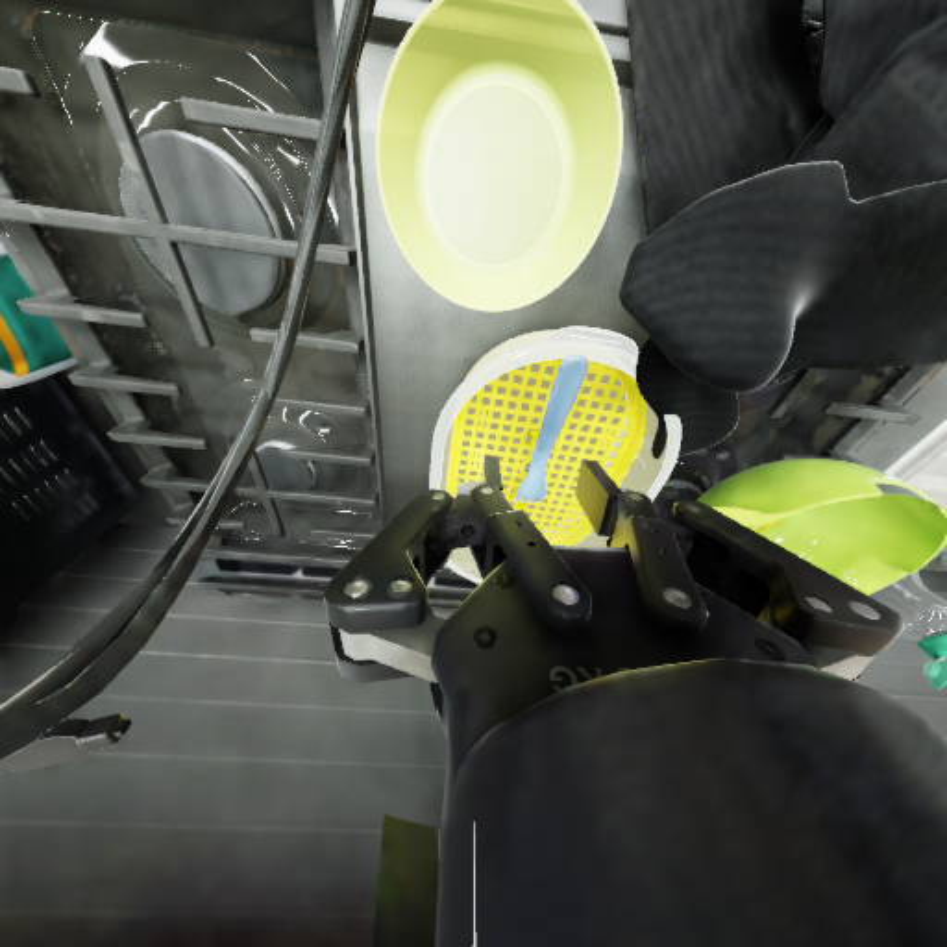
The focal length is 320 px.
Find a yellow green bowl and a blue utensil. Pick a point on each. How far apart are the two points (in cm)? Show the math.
Yellow green bowl: pixel (500, 121), depth ≈ 17.9 cm
Blue utensil: pixel (574, 374), depth ≈ 19.5 cm
Gap in the image plane ≈ 14.3 cm
Depth gap = 19.5 - 17.9 = 1.6 cm
Straight-line distance = √(gap in the image plane² + depth gap²) = √(14.3² + 1.6²) = 14.4 cm
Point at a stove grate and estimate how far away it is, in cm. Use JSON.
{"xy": [158, 228], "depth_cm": 20.7}
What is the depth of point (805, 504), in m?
0.23
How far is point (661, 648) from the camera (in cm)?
6.8
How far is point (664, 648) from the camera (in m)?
0.07
